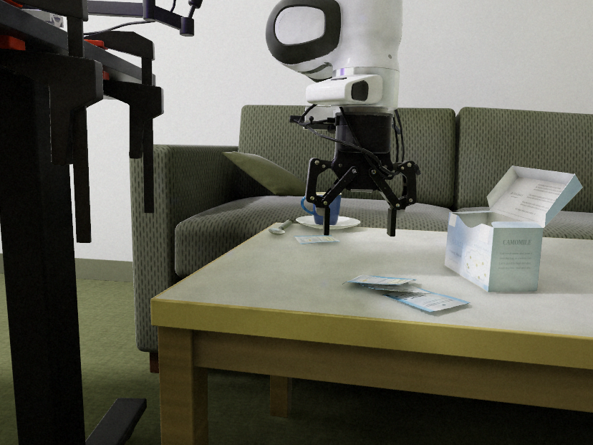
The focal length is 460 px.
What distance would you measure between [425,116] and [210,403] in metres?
1.127

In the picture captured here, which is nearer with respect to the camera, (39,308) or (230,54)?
(39,308)

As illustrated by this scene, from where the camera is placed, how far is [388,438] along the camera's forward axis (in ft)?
3.343

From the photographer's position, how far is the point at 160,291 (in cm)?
123.0

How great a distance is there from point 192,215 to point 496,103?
48.79 inches

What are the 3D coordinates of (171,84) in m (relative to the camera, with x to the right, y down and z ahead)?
(-0.531, -0.588, 1.962)

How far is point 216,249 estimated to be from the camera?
3.821 feet

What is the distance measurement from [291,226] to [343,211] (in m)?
0.257

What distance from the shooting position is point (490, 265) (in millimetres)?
558

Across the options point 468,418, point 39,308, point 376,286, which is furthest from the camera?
point 468,418

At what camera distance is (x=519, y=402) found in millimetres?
470

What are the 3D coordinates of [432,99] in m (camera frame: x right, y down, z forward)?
(0.538, -0.485, 1.790)

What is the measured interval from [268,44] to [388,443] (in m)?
0.854

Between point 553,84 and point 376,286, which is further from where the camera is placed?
point 553,84

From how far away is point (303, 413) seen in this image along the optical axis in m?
1.109

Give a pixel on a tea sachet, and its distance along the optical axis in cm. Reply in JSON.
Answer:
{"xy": [373, 281], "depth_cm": 57.7}

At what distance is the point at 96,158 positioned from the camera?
207.5cm

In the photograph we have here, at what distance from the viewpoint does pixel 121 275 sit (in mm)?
2140
